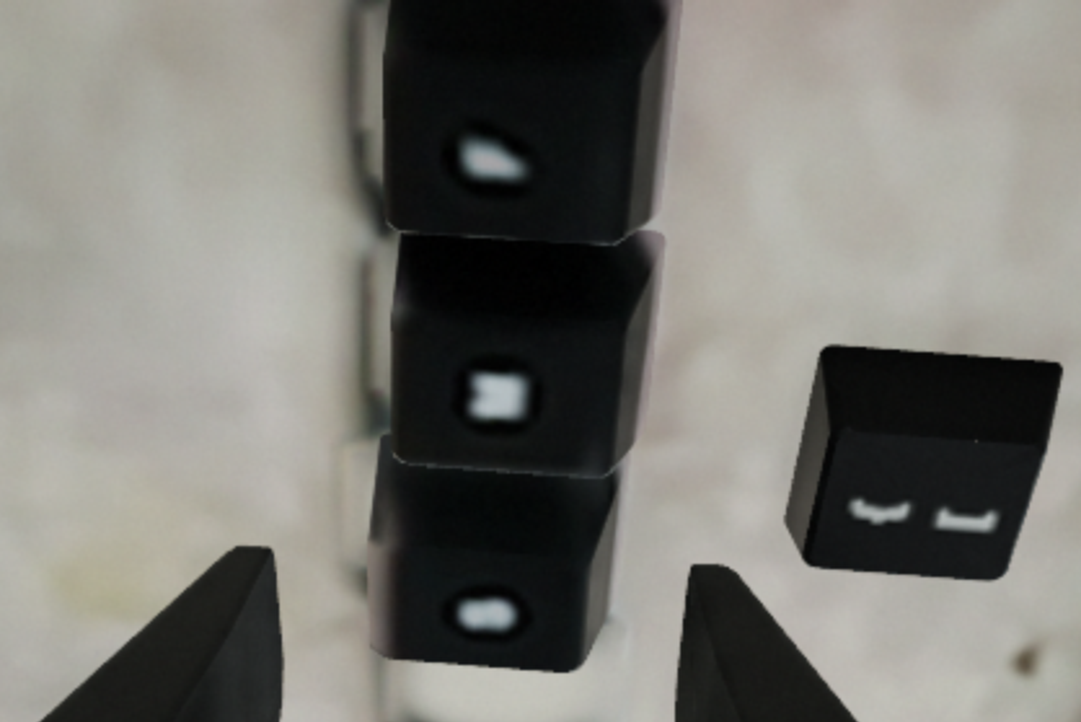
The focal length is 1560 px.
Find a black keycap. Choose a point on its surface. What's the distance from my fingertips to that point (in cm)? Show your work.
Where the fingertips would meet: at (480, 617), depth ≈ 11.7 cm
Black keycap: at (903, 477), depth ≈ 10.9 cm
Ahead = object depth − fingertip depth = 10.9 − 11.7 = -0.8 cm
Right of the fingertips ≈ 2.9 cm
Down from the fingertips ≈ -1.1 cm
Straight-line distance = √(ahead² + right² + down²) = √((-0.8)² + 2.9² + (-1.1)²) = 3.2 cm
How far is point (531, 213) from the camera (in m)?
0.099
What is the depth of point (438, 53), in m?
0.093
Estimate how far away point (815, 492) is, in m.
0.111
